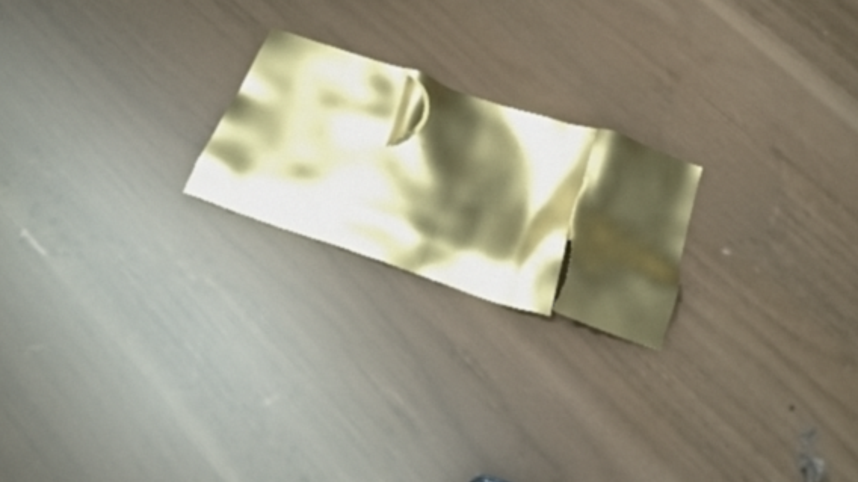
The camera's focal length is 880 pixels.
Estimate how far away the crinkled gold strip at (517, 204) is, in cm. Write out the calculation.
Physical size ~ 19.6 cm
Edge pixels: (223, 114), (681, 255)
Apparent size = sqrt((681 - 223)**2 + (255 - 114)**2) = 479 px
Distance = focal length * physical size / apparent size = 880 * 19.6 / 479 = 36.0 cm
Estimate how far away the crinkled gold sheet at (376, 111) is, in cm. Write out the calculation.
Physical size ~ 3.4 cm
Edge pixels: (350, 129), (418, 84)
Apparent size = sqrt((418 - 350)**2 + (129 - 84)**2) = 82 px
Distance = focal length * physical size / apparent size = 880 * 3.4 / 82 = 36.5 cm
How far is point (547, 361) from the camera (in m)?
0.339
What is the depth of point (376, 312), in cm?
34.1
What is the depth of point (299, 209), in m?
0.350
